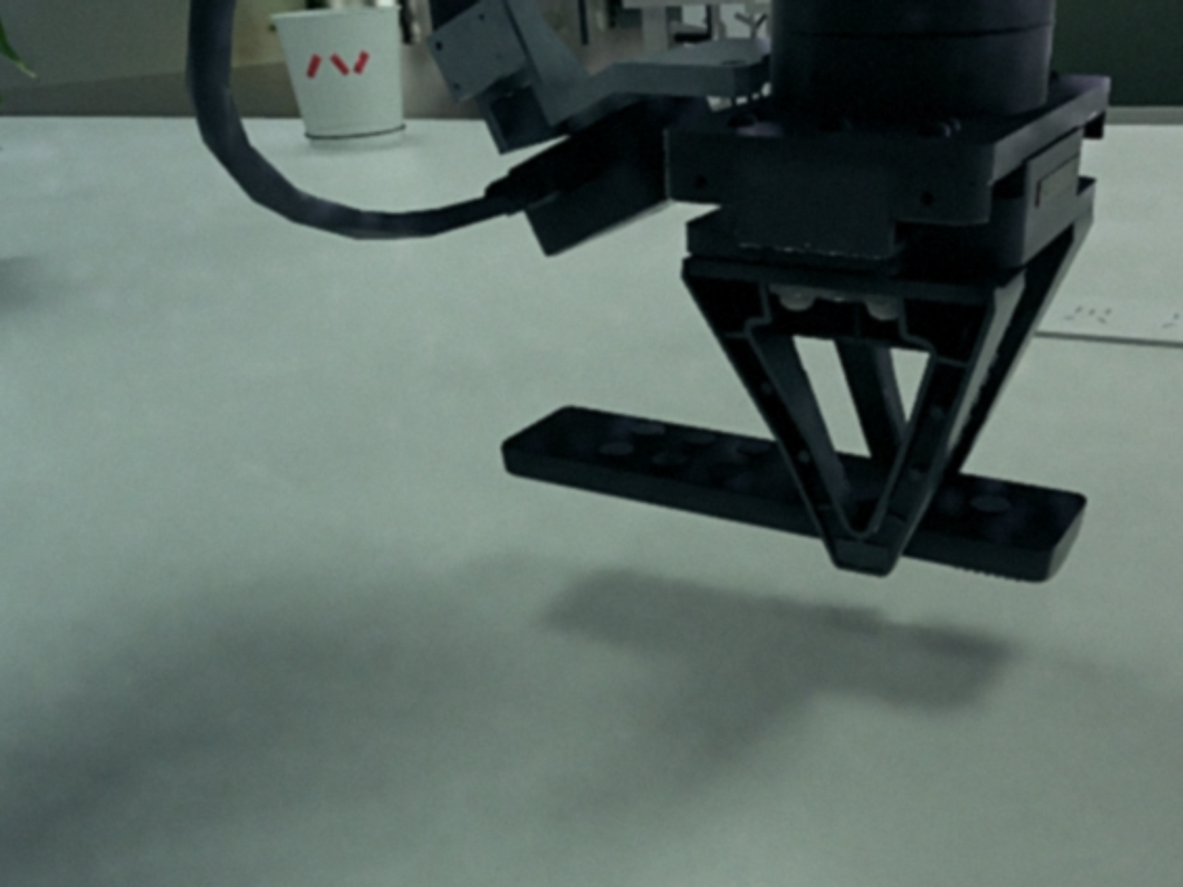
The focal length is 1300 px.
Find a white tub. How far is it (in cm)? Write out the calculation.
Location: (336, 51)
Opposite edges: (292, 82), (400, 74)
Size in the image = sqrt((400 - 292)**2 + (82 - 74)**2) = 108 px
Actual size ~ 9.7 cm
Distance = focal length * actual size / size in the image = 1300 * 9.7 / 108 = 116.8 cm
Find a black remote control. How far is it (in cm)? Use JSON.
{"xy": [662, 460], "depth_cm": 33.4}
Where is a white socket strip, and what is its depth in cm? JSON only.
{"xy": [1108, 326], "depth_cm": 54.7}
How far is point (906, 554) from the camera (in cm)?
30.1
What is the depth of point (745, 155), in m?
0.242
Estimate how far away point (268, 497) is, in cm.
44.0
